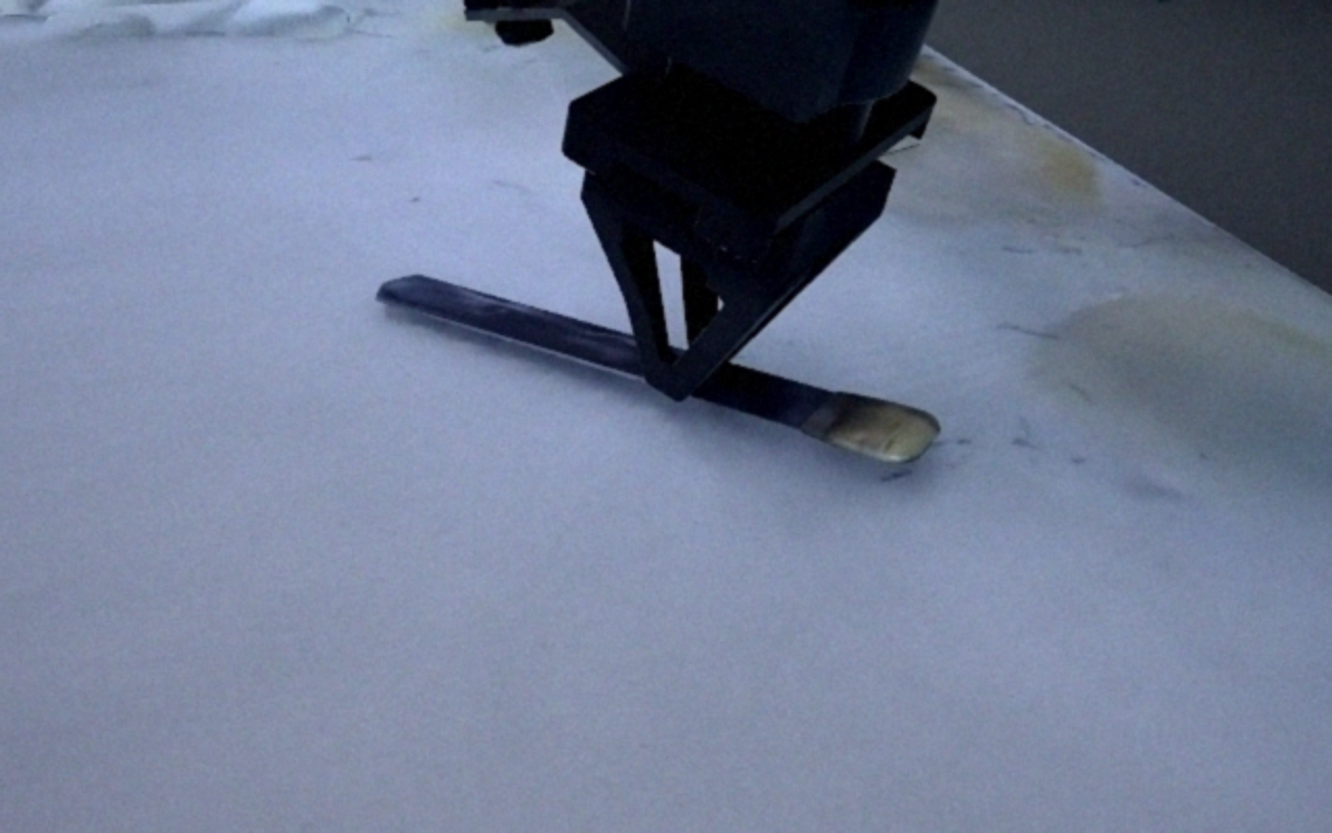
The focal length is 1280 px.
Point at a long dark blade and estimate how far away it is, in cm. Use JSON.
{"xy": [812, 415], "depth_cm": 39.3}
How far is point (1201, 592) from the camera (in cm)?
34.6
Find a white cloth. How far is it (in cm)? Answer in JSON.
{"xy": [138, 23], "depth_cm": 77.6}
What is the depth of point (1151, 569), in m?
0.354
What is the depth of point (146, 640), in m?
0.336
